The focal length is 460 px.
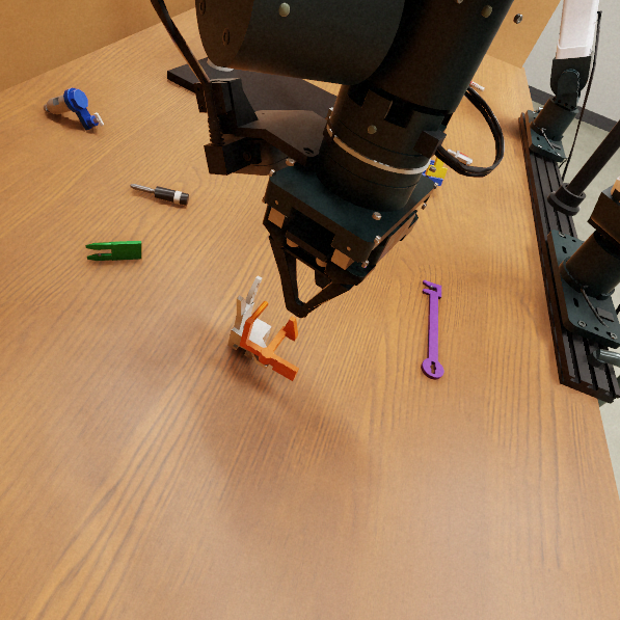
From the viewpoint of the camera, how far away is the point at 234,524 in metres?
0.31

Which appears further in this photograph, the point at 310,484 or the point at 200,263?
the point at 200,263

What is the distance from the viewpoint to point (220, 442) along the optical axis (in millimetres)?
345

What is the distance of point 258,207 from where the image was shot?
1.821 ft

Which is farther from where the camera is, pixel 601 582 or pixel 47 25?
pixel 47 25

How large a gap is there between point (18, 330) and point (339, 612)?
31.4cm

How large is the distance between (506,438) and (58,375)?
1.269 ft

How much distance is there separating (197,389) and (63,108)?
406 millimetres

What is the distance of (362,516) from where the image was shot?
0.34 m

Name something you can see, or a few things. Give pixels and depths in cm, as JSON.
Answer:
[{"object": "blue fitting", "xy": [78, 104], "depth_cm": 53.8}, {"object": "green bar", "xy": [131, 249], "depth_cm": 43.3}, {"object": "black handled rod", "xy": [185, 197], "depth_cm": 50.9}]

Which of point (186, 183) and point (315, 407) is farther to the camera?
point (186, 183)

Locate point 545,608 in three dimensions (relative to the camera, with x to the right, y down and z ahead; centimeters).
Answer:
(17.1, 21.7, 32.8)

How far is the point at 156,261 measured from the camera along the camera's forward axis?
0.45m

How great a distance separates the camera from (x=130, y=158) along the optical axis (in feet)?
1.81

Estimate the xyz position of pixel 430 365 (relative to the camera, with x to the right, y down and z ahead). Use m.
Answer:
(0.119, 0.055, 0.450)

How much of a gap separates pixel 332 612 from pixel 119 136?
55.9cm

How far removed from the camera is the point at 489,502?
1.223 feet

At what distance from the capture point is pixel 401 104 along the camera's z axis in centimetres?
21.2
